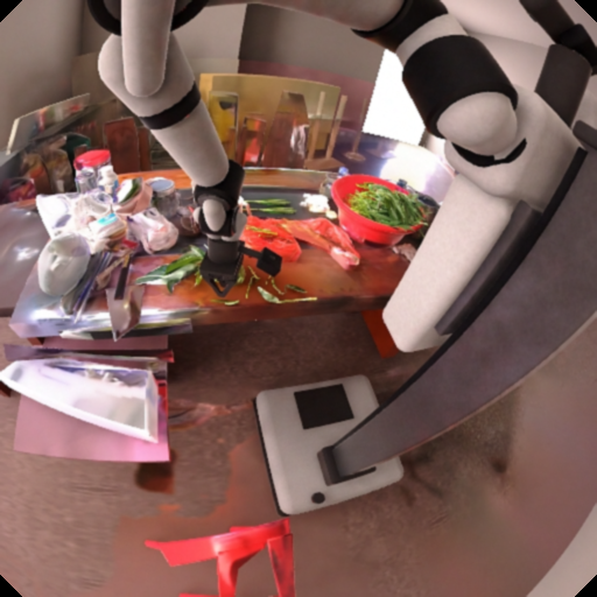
- How far does point (219, 404) lie from the point of view of this shot, in cm?
- 111.0 cm
- Say which is nearer to the lens: point (105, 508) or the white box at pixel (132, 392).
- the white box at pixel (132, 392)
- What's the front-to-back distance from the red stool at pixel (194, 549) to point (103, 468), relative to the camera, in cm?
- 33.9 cm
- Which sits further from the lens, point (51, 153) or point (139, 477)?
- point (51, 153)
- How far off is point (533, 470) from whoever took this picture, in cm?
- 101.0 cm
- More than 80 cm between the camera and point (317, 358)? Answer yes or no.
- yes
